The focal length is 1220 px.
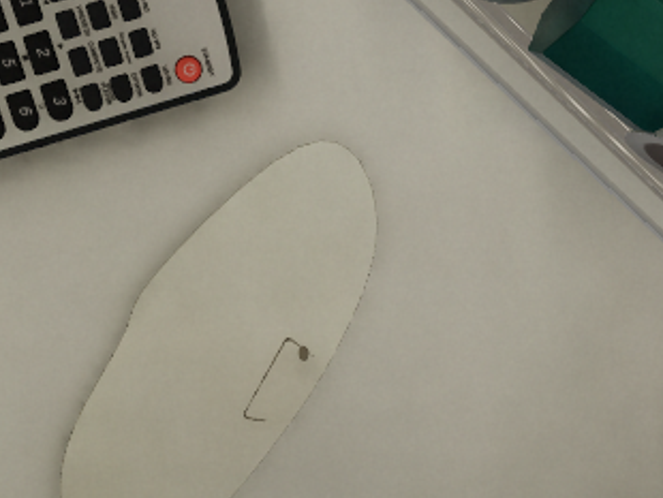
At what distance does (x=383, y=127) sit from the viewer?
369 mm

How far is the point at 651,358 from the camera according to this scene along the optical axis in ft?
1.294

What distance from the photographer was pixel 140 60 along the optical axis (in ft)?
1.101

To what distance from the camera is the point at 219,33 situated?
0.336 meters

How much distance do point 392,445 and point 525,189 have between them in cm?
9.2

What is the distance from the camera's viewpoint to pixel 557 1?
35.6 centimetres

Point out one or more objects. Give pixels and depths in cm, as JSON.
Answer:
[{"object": "black silver remote control", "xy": [120, 16], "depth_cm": 33.2}]

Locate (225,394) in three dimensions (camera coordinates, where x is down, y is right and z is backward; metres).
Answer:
(0.046, -0.033, -0.381)

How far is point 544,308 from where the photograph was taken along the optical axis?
387mm

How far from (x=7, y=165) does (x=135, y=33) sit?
62 millimetres

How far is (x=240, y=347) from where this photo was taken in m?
0.377

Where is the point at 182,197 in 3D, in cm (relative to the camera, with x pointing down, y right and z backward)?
(-1.6, -4.5, -36.7)

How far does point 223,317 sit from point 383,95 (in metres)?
0.084

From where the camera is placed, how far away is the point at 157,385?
1.236ft

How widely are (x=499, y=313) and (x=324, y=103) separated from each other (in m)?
0.087
